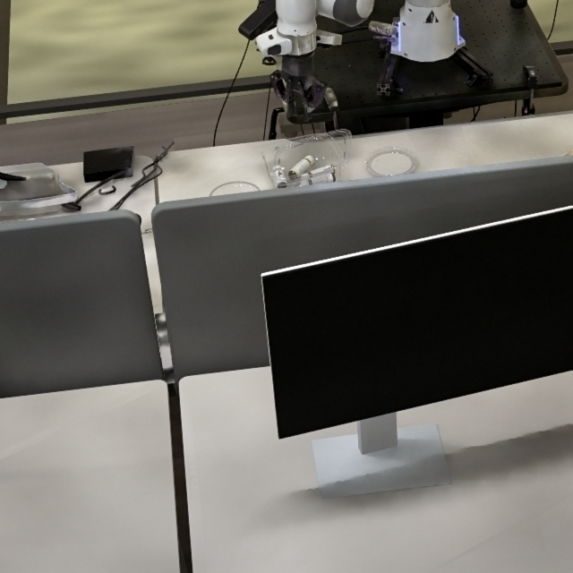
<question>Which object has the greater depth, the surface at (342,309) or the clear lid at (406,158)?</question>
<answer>the clear lid at (406,158)</answer>
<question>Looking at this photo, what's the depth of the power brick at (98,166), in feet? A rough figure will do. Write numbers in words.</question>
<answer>twelve feet</answer>
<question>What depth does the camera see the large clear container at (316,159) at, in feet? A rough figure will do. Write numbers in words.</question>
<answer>twelve feet</answer>
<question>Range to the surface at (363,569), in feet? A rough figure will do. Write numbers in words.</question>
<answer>nine feet</answer>
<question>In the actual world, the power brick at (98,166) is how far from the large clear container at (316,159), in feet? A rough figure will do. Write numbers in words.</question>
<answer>two feet</answer>
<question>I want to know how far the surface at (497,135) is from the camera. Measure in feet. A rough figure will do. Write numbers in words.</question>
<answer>thirteen feet</answer>
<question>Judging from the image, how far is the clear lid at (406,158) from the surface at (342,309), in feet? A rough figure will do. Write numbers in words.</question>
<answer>four feet</answer>
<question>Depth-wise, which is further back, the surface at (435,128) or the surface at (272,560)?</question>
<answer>the surface at (435,128)</answer>
